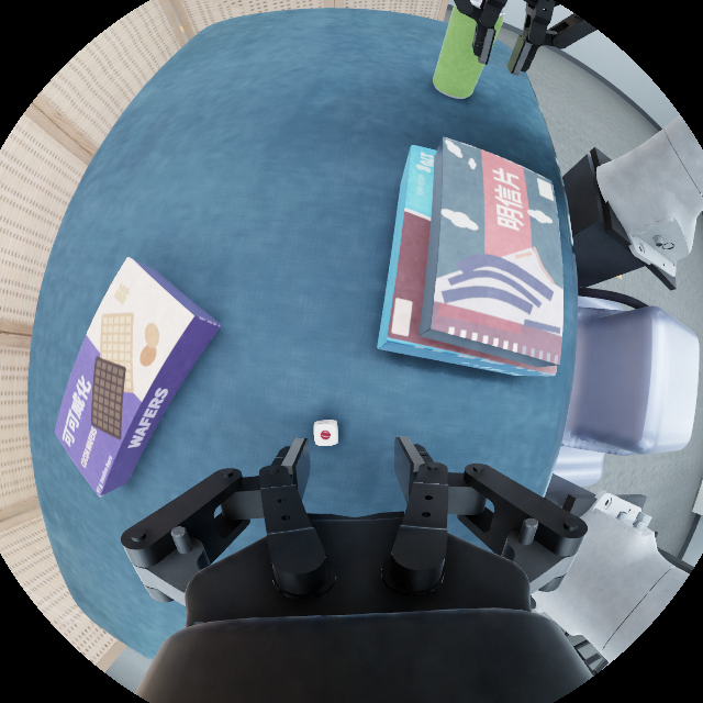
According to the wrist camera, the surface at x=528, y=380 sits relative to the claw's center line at 25mm up.
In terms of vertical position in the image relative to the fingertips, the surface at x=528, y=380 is further up.
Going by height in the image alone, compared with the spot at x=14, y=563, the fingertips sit higher.
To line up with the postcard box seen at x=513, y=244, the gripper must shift right.
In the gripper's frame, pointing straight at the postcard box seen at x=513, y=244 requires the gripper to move up.
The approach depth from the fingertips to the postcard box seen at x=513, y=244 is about 9mm.
